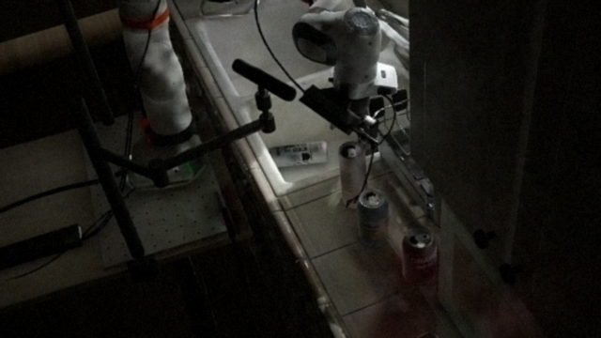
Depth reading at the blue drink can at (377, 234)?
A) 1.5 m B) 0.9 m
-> A) 1.5 m
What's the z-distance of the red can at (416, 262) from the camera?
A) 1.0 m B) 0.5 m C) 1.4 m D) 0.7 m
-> C) 1.4 m
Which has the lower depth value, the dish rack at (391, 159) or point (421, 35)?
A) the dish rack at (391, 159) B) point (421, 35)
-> B) point (421, 35)
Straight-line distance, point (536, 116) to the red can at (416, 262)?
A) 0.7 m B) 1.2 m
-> A) 0.7 m
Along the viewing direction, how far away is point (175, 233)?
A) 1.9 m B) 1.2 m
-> A) 1.9 m
